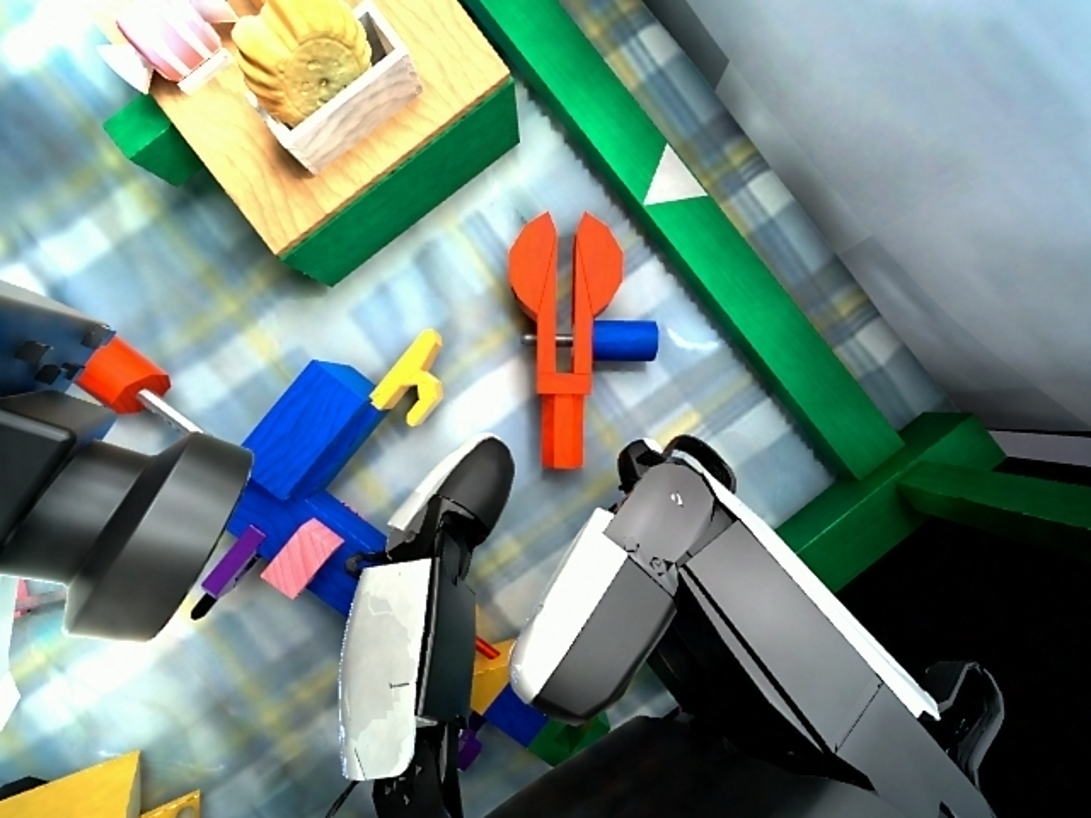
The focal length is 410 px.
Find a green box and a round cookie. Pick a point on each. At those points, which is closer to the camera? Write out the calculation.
Green box: pixel (456, 154), depth ≈ 17.4 cm
Round cookie: pixel (305, 72), depth ≈ 12.8 cm
Depths: 12.8 < 17.4
Closer: round cookie
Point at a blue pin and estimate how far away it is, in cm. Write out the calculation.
Position in the image: (624, 338)
Opposite edges: (591, 340), (657, 340)
Apparent size = 657 - 591 = 66 px
Actual size ≈ 2.9 cm
Depth = focal length * actual size / apparent size = 410 * 2.9 / 66 = 18.0 cm
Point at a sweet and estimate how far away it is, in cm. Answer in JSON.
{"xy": [161, 23], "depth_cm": 13.7}
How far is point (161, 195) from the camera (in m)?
0.199
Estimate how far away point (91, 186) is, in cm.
19.9
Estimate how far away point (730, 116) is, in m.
0.199
